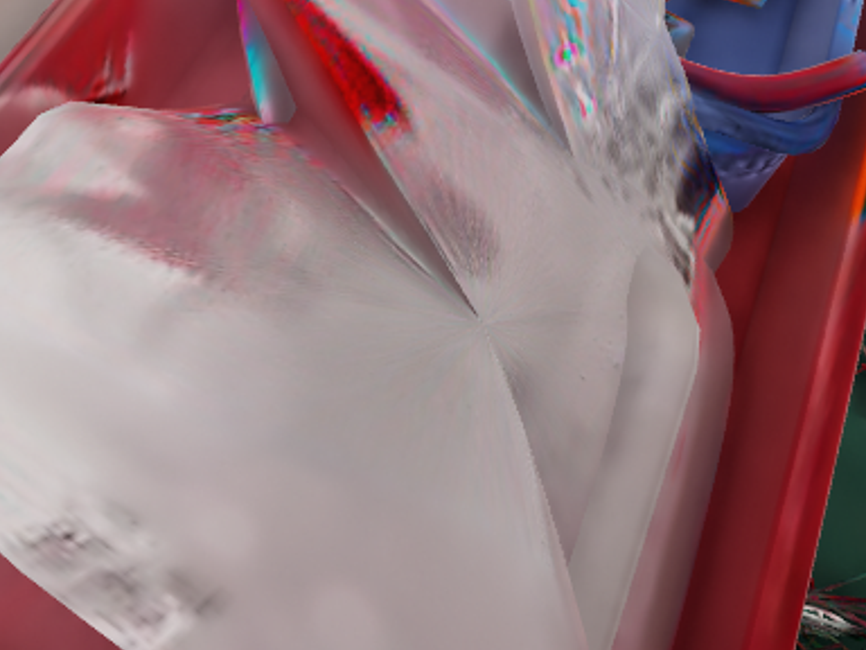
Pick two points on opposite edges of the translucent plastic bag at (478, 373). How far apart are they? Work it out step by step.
Real size ≈ 18.1 cm
Edges: (245, 65), (676, 635)
Size in pixels = √((676 − 245)² + (635 − 65)²) = 715 px
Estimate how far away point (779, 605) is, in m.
0.23
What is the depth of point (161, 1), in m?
0.35
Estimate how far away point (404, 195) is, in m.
0.24
